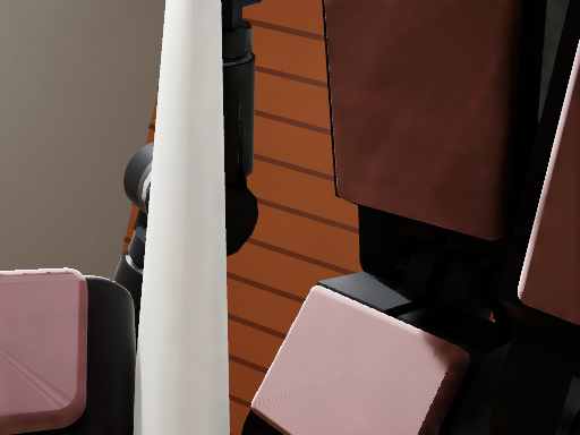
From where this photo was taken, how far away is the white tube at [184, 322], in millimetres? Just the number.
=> 81
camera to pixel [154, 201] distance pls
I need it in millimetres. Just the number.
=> 97
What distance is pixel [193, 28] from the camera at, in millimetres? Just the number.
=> 123
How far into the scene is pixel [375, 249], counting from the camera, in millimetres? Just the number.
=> 85
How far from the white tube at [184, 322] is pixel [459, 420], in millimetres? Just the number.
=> 39
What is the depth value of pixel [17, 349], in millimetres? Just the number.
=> 71
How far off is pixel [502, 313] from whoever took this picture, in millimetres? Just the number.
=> 72
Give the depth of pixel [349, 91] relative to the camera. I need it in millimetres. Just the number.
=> 69
